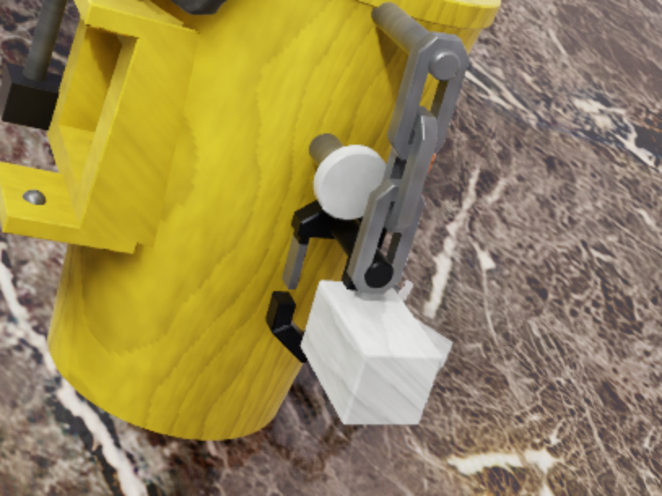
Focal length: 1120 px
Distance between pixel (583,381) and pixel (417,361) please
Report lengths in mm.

242 mm

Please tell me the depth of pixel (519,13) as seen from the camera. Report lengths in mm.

518 mm

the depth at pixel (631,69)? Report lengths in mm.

527 mm

